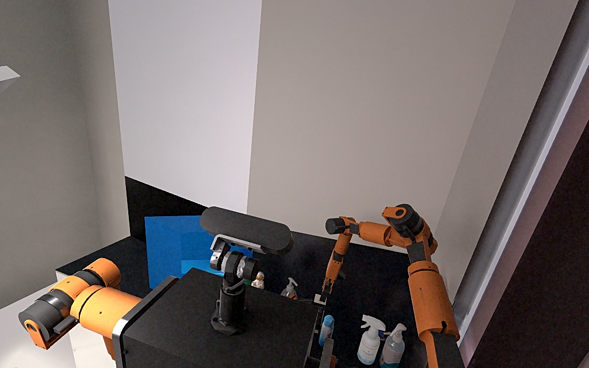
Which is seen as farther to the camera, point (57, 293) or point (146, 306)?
point (57, 293)

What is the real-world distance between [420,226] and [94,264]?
2.458ft

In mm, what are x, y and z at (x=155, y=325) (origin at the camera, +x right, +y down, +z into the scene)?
(-225, 228, 451)

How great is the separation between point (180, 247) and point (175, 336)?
698 mm

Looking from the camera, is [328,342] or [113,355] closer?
[328,342]

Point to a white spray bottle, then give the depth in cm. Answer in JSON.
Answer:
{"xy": [369, 356], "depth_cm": 102.7}

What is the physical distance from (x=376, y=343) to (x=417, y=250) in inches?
23.22

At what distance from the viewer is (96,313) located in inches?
21.09

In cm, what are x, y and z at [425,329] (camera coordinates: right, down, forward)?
(22.5, 24.9, 48.0)

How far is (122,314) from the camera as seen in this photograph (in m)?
0.530

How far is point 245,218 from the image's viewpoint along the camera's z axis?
1.480 feet

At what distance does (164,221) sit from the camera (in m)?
1.125

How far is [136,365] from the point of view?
446 millimetres

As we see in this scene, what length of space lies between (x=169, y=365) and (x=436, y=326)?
0.432 m

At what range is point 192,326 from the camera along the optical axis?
0.457 meters

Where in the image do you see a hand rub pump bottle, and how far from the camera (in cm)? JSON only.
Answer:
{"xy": [391, 353], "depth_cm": 99.5}

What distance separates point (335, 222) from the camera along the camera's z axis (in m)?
0.917

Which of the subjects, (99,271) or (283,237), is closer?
(283,237)

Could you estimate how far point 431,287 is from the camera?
525 millimetres
